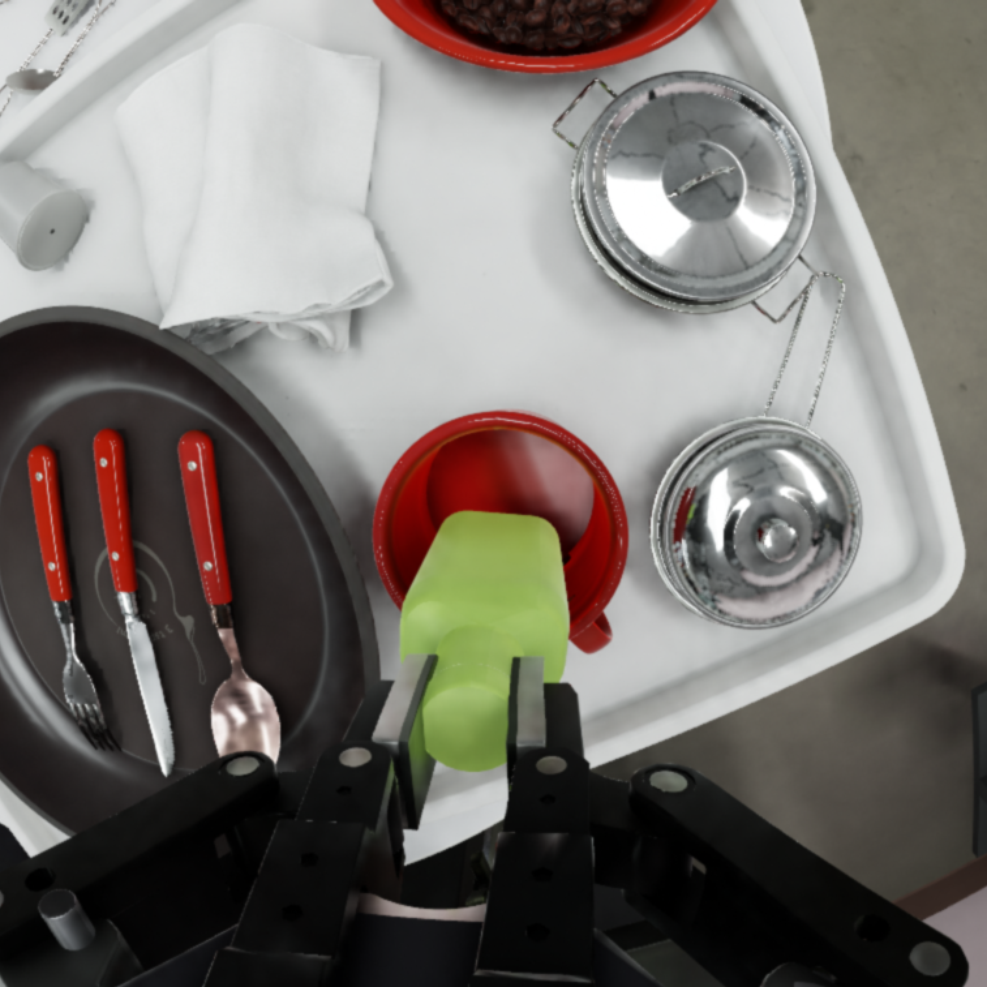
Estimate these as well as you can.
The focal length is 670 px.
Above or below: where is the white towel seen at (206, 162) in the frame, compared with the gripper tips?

above

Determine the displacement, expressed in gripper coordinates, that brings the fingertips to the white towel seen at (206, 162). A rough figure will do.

12 cm to the left, 15 cm up, 11 cm forward

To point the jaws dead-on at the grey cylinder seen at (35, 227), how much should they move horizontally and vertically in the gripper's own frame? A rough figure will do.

23 cm to the left, 15 cm up

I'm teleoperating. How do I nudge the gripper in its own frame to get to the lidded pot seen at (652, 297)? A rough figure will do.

6 cm to the right, 9 cm up, 14 cm forward

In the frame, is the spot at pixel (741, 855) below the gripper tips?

yes

